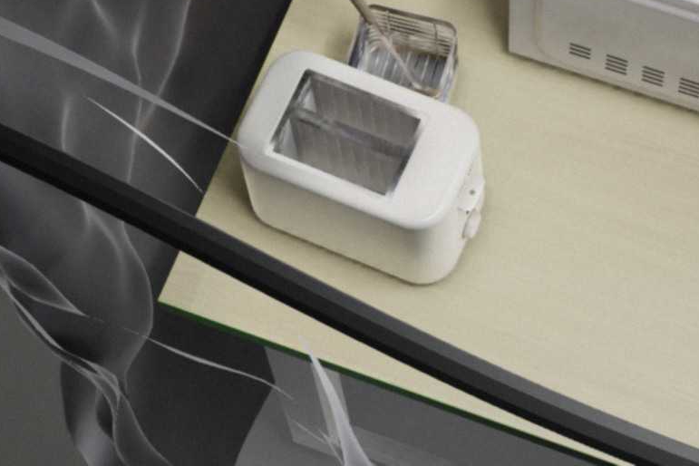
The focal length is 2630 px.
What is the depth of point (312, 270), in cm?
257.2
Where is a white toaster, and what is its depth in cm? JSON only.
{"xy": [373, 163], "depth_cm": 247.1}
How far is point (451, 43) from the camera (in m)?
2.593
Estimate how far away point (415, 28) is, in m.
2.663
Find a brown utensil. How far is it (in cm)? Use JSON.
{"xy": [371, 19], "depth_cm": 255.5}
